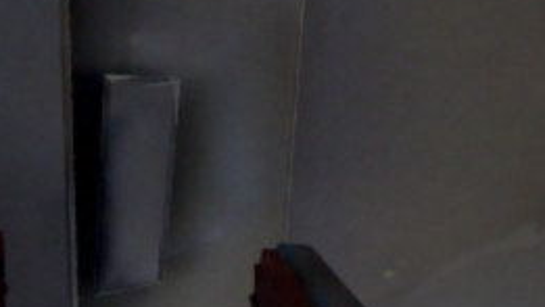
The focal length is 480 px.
depth from camera for the rectangular block at (145, 130)
In cm, please.
10 centimetres.
Looking at this photo, what's the depth of pixel (126, 128)? In cm, please.
10 centimetres.
does the camera sit more than 22 centimetres from pixel (188, 38)
Write 1 for yes and 0 for no.
0
Guess how far pixel (113, 172) is from the lens. In cm, please.
10 centimetres.
Please give distance of pixel (113, 172) from pixel (126, 128). In cm, please.
1 centimetre.
